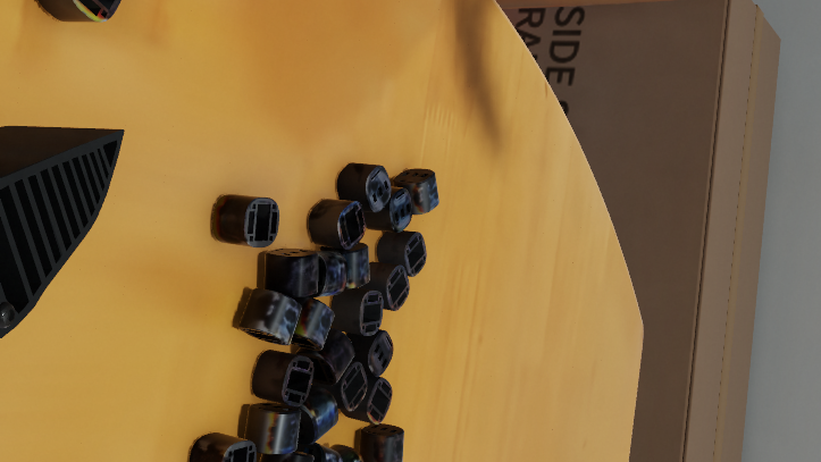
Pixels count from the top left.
Relative to where the gripper currently aims, the black housing seen at (292, 378) lies 0.7 cm right and 11.6 cm down.
To line the gripper up with pixel (248, 213), it should move 0.3 cm right and 5.6 cm down.
To center pixel (318, 445) on the tool axis, the gripper moves 1.4 cm right and 13.9 cm down.
Moving straight along its axis, the tool tip reaches the level of the black housing seen at (292, 378) after 12.1 cm.
The along-axis distance from the fingertips to pixel (318, 445) works out to 12.4 cm.
